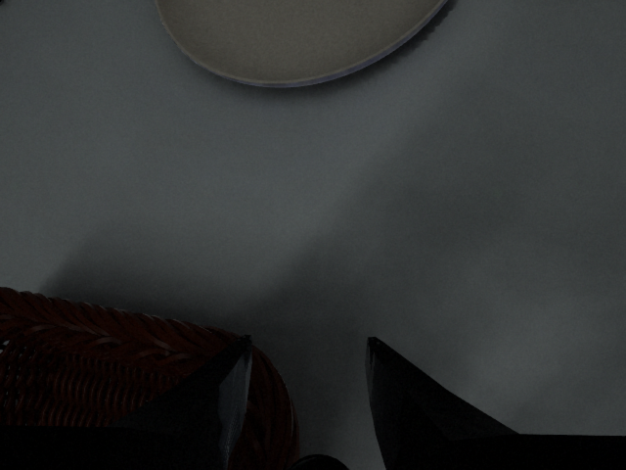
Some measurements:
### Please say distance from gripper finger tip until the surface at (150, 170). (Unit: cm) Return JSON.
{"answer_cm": 19.3}

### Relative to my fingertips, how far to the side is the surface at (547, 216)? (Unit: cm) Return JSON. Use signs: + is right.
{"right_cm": 11.7}

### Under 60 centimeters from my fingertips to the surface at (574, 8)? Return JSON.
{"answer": true}

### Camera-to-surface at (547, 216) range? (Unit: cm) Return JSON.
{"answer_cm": 21.0}

